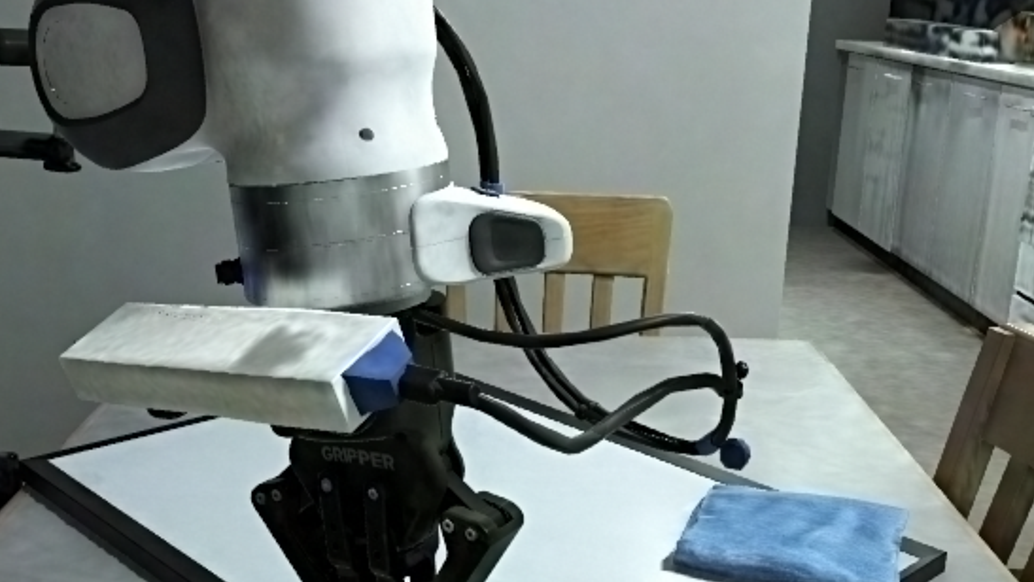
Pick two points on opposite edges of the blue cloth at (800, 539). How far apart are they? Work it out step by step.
Physical size ≈ 14.9 cm
Opposite edges: (686, 523), (899, 554)
Size in pixels = √((899 − 686)² + (554 − 523)²) = 215 px
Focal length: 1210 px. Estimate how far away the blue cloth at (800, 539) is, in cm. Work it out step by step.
Distance = focal length × physical size / size in pixels = 1210 × 14.9 / 215 = 83.9 cm
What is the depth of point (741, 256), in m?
2.263
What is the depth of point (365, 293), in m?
0.446
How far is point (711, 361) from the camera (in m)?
1.342
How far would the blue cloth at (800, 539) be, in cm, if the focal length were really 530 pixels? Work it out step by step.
Distance = focal length × physical size / size in pixels = 530 × 14.9 / 215 = 36.7 cm
